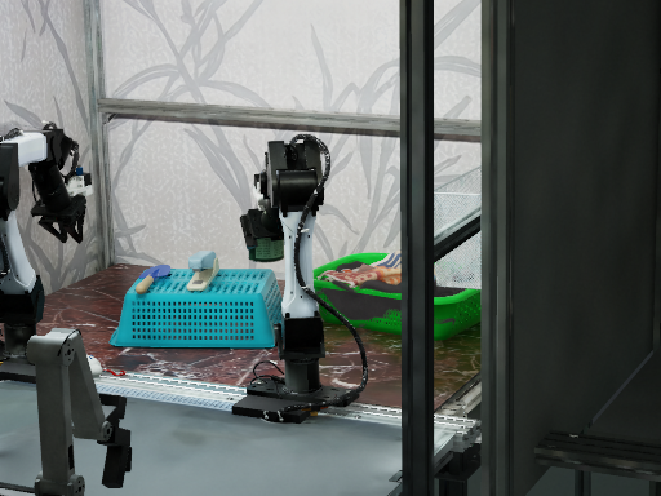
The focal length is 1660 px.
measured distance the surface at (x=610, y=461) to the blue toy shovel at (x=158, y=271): 4 ft
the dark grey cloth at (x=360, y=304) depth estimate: 11 ft
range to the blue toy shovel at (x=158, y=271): 11 ft
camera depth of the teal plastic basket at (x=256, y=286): 11 ft
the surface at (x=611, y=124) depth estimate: 10 ft
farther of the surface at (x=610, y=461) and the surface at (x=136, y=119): the surface at (x=136, y=119)
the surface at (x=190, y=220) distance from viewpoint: 13 ft
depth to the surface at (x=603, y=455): 9 ft
